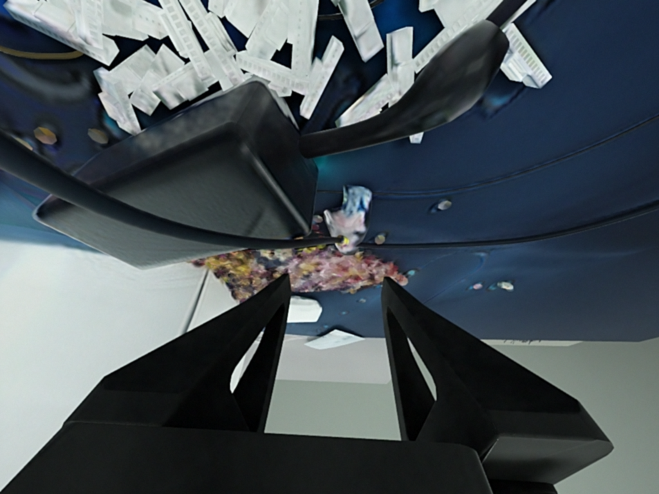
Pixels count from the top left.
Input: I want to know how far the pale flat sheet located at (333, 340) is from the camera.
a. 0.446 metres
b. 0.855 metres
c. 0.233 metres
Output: a
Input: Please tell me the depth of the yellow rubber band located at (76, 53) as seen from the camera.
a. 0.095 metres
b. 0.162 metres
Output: a
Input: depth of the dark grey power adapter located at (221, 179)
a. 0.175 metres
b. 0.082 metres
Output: b
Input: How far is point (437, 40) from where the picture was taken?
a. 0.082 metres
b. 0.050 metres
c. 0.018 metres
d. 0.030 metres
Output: a
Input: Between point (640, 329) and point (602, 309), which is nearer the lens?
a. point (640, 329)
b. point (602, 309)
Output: b
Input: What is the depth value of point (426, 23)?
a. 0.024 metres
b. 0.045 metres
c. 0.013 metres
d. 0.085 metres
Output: d
